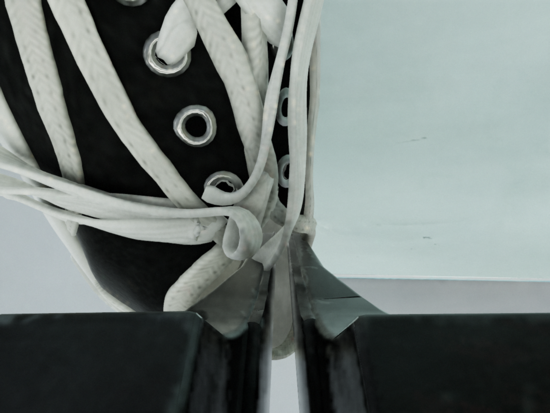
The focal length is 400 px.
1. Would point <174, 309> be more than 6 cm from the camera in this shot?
yes
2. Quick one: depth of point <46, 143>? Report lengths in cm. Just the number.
9.4
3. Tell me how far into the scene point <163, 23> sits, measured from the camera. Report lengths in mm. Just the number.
83
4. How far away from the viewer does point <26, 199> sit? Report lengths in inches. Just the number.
4.3
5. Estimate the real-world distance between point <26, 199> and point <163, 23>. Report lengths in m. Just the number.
0.062
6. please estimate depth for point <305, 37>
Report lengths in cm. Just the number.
8.6
